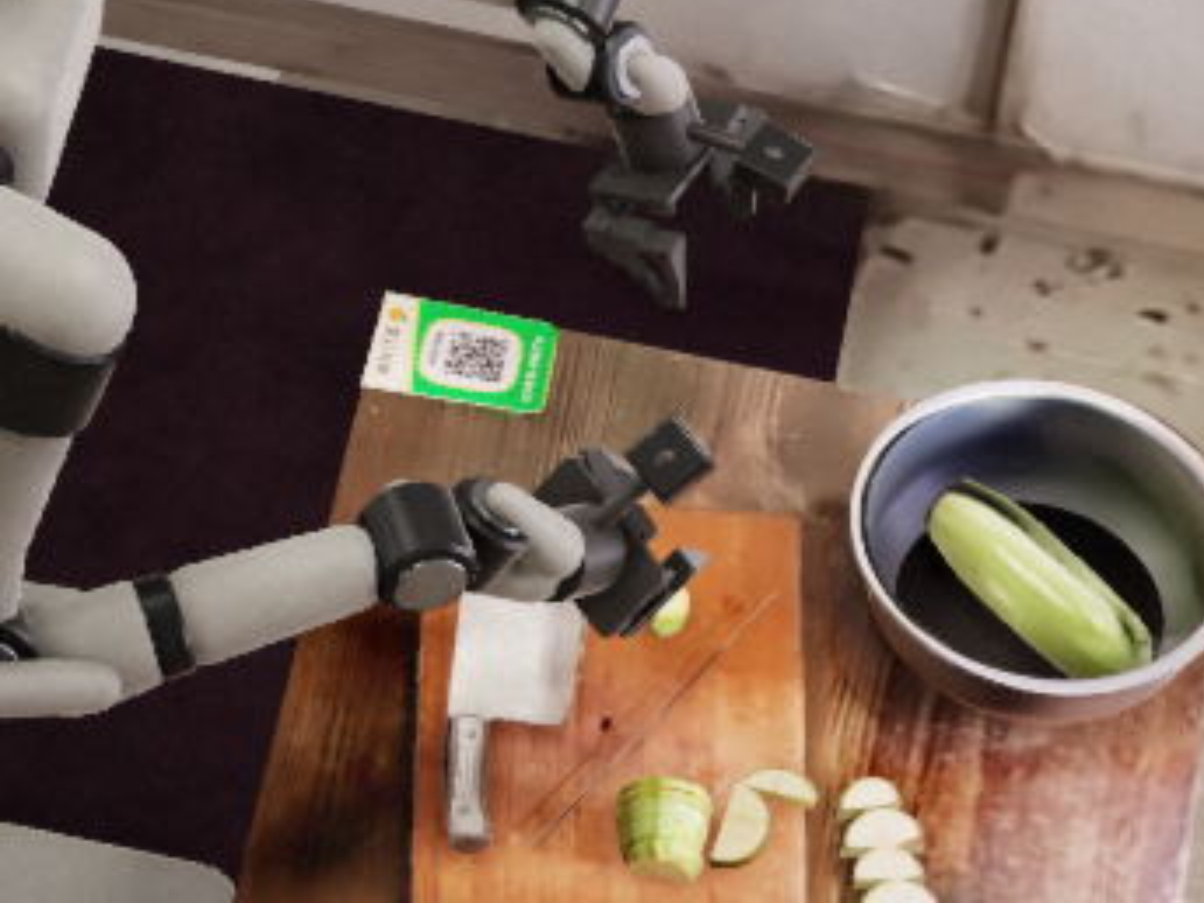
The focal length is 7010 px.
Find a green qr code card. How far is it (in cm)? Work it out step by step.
Pixel: (456, 369)
Endpoints: (375, 338), (552, 372)
Apparent size = √((552 - 375)² + (372 - 338)²) = 180 px
Actual size ≈ 12.3 cm
Depth = focal length · actual size / apparent size = 7010 · 12.3 / 180 = 479.0 cm
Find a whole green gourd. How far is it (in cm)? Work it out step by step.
Pixel: (1107, 638)
Endpoints: (1004, 619), (1070, 553)
Apparent size = √((1070 - 1004)² + (619 - 553)²) = 93 px
Actual size ≈ 6.3 cm
Depth = focal length · actual size / apparent size = 7010 · 6.3 / 93 = 474.9 cm
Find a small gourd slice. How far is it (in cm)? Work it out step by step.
Pixel: (782, 782)
Endpoints: (745, 775), (815, 792)
Apparent size = √((815 - 745)² + (792 - 775)²) = 72 px
Actual size ≈ 4.7 cm
Depth = focal length · actual size / apparent size = 7010 · 4.7 / 72 = 457.6 cm
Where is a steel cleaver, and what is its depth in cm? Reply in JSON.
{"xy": [530, 677], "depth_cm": 460.2}
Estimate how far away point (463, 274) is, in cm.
581.5
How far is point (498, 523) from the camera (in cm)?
430.5
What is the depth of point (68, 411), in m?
4.077
